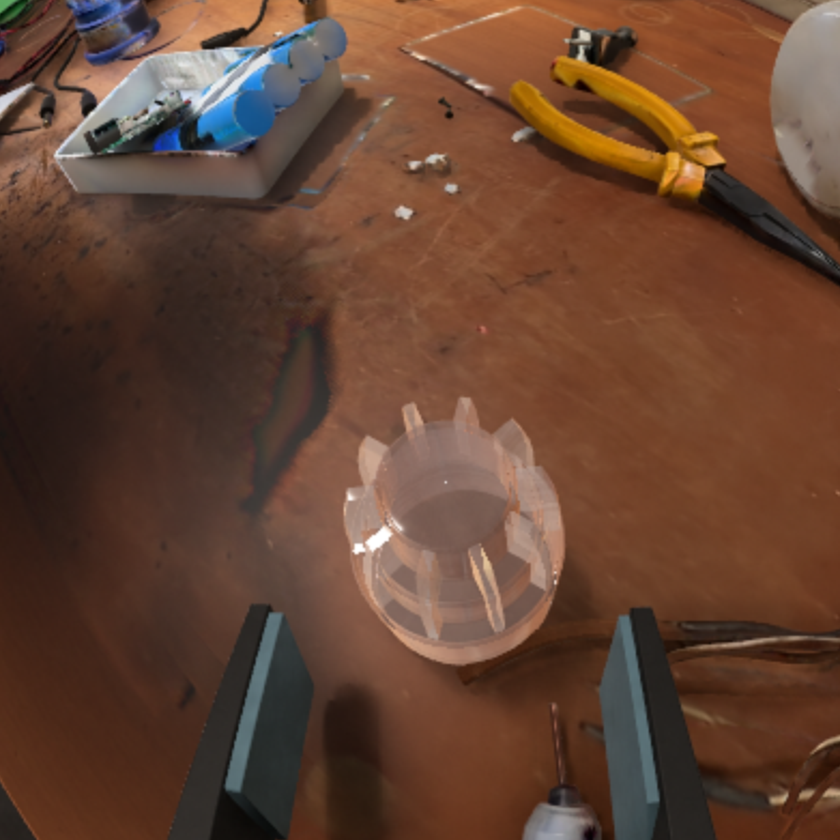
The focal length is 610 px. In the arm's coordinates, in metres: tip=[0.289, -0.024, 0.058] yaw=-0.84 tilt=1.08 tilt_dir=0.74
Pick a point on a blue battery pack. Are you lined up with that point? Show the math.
Blue battery pack: at (207, 127)
Going straight down, the gripper lands at: (459, 666)
Offset right in the image: about -0.098 m
Offset up in the image: about 0.180 m
Image right, in the arm's axes = (cos(yaw), sin(yaw)) = (cos(-0.84), sin(-0.84)) = (0.667, -0.745)
Image up, in the arm's axes = (-sin(yaw), cos(yaw)) = (0.745, 0.667)
Move = offset right * image right + offset up * image up = -0.098 * (0.667, -0.745) + 0.180 * (0.745, 0.667) = (0.069, 0.193) m
Goal = tip + move = (0.289, -0.024) + (0.069, 0.193) = (0.358, 0.169) m
Distance to move = sqrt(0.069^2 + 0.193^2) = 0.205 m
Lined up (within 0.02 m)? 0.205 >= 0.02, so no
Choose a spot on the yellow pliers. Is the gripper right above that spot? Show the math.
Yellow pliers: at (697, 170)
Going straight down, the gripper lands at: (459, 666)
Offset right in the image: about 0.084 m
Offset up in the image: about 0.170 m
Image right, in the arm's axes = (cos(yaw), sin(yaw)) = (cos(-0.84), sin(-0.84)) = (0.667, -0.745)
Image up, in the arm's axes = (-sin(yaw), cos(yaw)) = (0.745, 0.667)
Move = offset right * image right + offset up * image up = 0.084 * (0.667, -0.745) + 0.170 * (0.745, 0.667) = (0.183, 0.051) m
Goal = tip + move = (0.289, -0.024) + (0.183, 0.051) = (0.472, 0.027) m
Distance to move = sqrt(0.183^2 + 0.051^2) = 0.190 m
Lined up (within 0.02 m)? 0.190 >= 0.02, so no
